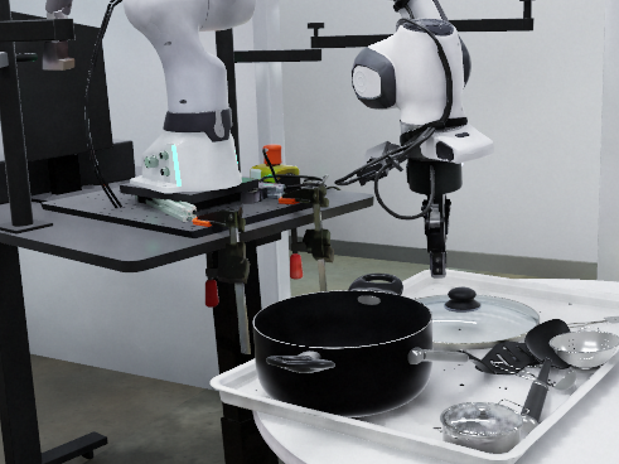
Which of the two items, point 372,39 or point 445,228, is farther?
point 372,39

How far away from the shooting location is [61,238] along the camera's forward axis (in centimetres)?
161.7

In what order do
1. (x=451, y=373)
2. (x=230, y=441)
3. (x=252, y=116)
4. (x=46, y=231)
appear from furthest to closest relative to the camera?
1. (x=252, y=116)
2. (x=230, y=441)
3. (x=46, y=231)
4. (x=451, y=373)

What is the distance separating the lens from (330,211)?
1.776 meters

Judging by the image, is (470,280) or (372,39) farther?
(372,39)

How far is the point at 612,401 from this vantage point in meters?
1.261

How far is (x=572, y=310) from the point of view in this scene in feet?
5.265

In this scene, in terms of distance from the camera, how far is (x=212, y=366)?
3.166 metres

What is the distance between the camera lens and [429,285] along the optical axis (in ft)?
5.830

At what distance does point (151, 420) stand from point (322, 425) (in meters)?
1.859

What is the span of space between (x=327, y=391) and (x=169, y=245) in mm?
457

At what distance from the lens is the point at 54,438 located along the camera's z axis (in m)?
2.864

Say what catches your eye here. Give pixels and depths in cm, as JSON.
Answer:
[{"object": "black pot", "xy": [337, 362], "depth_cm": 119.1}, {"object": "small metal bowl", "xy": [584, 356], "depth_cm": 131.4}, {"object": "black spatula", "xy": [465, 356], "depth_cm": 127.9}]

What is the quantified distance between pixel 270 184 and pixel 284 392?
26.58 inches

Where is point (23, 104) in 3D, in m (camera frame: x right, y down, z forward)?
(-0.564, -0.252, 1.875)

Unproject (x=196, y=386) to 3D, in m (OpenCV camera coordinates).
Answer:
(-0.383, 0.521, 3.221)

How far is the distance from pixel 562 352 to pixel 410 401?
0.756 feet

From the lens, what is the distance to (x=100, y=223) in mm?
1724
